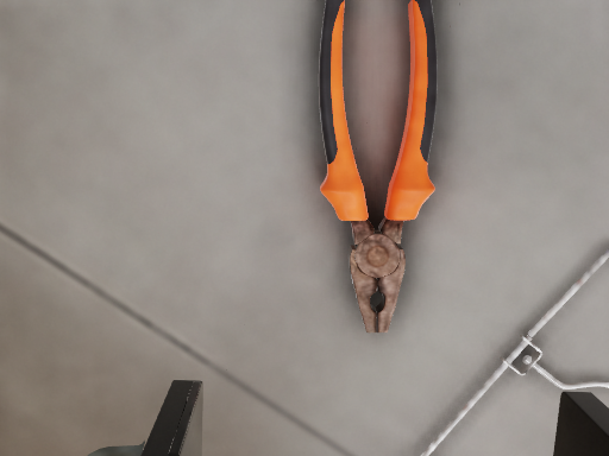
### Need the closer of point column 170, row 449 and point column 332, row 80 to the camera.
point column 170, row 449

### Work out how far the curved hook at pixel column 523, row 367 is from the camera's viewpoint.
12.2 inches or so.

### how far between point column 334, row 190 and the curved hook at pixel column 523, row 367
Looks like 5.1 inches.

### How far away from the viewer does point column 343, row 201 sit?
10.9 inches or so.

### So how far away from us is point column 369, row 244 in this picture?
It's roughly 11.2 inches from the lens.

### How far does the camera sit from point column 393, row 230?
Maybe 11.1 inches.

